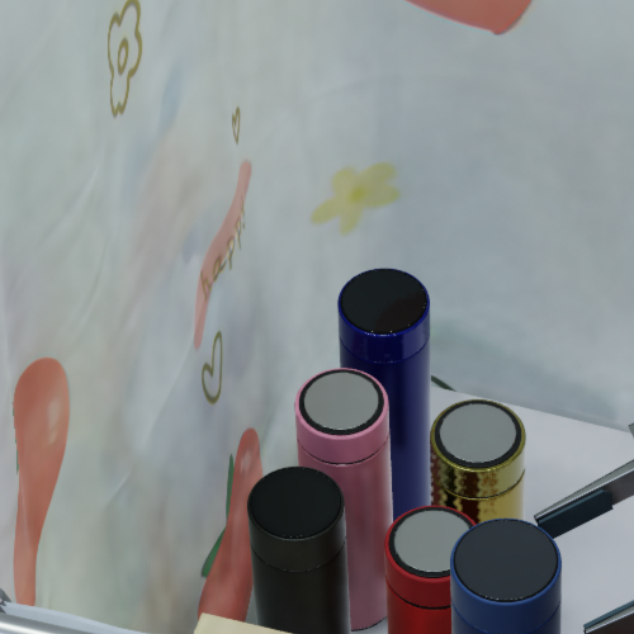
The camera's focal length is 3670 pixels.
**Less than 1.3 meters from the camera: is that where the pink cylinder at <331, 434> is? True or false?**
False.

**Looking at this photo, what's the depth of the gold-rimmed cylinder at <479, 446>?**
2.44 meters.

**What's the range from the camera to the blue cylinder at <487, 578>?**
2.11 meters or so.

